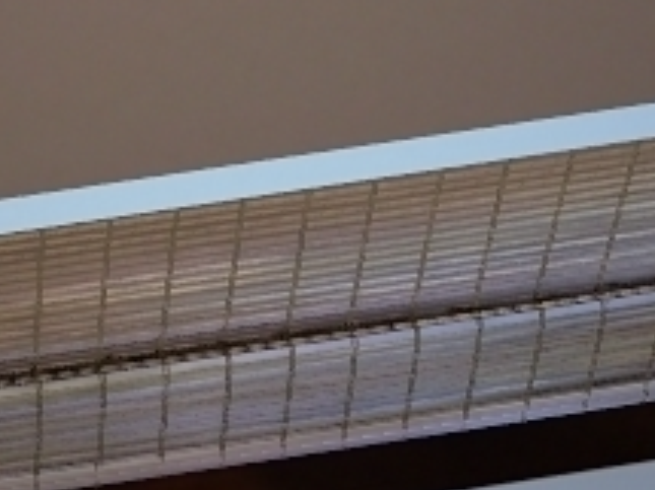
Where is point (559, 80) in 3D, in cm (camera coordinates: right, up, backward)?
(16.1, 11.4, -409.7)

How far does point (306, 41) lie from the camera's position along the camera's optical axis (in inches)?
156.09

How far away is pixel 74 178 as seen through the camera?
4086 millimetres

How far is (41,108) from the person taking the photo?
397.8 cm

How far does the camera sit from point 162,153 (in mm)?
4079

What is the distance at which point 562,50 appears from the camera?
4.054 m

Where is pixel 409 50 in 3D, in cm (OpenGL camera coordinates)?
(5.6, 13.2, -400.8)

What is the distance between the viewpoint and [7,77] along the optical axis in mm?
3927

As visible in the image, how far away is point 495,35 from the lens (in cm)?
401.3

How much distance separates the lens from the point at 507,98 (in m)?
4.107

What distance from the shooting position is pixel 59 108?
13.068 feet
